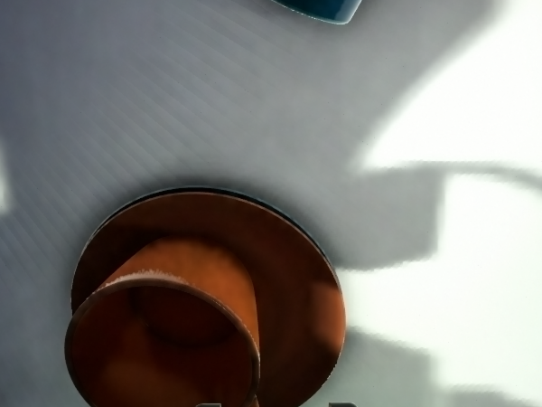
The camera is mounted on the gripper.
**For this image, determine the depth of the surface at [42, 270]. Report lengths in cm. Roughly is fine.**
~22 cm

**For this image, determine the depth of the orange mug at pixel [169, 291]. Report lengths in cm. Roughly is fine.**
~20 cm

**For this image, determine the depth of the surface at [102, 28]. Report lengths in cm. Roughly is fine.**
~18 cm

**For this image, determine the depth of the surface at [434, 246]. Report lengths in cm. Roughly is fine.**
~20 cm

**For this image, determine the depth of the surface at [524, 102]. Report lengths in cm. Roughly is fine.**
~18 cm

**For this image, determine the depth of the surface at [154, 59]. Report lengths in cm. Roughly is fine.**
~19 cm

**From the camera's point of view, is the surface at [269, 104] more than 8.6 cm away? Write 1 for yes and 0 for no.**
1

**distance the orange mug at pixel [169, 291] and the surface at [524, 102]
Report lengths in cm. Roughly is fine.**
~13 cm

